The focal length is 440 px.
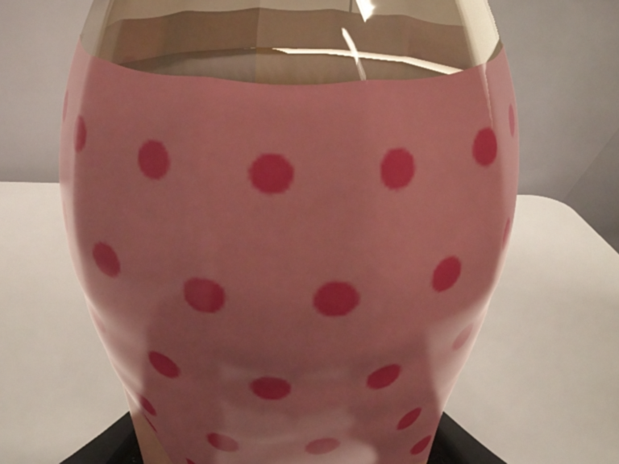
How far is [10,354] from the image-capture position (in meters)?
0.237

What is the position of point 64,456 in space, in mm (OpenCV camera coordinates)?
(-107, 98, 190)

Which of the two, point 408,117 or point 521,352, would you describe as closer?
point 408,117

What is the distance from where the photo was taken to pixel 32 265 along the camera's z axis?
0.306 metres

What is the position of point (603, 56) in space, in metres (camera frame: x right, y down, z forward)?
(0.246, -0.147, 0.381)

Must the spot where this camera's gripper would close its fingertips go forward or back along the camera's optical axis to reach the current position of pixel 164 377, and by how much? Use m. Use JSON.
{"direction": "back", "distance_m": 0.068}

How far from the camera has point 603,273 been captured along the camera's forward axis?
317 millimetres

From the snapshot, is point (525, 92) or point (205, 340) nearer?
point (205, 340)

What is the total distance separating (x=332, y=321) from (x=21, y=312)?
28.8 centimetres

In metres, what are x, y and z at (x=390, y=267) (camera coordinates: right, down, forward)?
(0.007, 0.003, 0.041)

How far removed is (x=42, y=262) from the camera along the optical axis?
0.309m

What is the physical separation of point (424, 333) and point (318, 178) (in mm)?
21

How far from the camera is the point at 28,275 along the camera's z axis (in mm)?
296

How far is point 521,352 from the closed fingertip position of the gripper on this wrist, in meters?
0.183

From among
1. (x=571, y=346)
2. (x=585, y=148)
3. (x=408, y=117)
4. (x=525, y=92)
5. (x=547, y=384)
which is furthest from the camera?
(x=585, y=148)

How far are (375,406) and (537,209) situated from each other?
396 mm

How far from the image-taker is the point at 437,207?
0.042 meters

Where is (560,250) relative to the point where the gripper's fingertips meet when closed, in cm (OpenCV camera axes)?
(19.4, -3.8, 22.2)

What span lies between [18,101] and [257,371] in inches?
17.41

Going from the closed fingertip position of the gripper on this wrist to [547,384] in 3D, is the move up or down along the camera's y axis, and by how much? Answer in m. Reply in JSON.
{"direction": "down", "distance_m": 0.027}

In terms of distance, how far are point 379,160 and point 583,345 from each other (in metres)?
0.274

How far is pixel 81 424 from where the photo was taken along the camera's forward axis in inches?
8.00

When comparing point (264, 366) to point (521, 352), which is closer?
point (264, 366)

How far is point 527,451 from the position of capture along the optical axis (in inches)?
7.90

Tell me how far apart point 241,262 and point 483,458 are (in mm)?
74

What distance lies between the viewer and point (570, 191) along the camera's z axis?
448mm

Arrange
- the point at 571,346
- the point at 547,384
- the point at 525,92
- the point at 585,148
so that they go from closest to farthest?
1. the point at 547,384
2. the point at 571,346
3. the point at 525,92
4. the point at 585,148
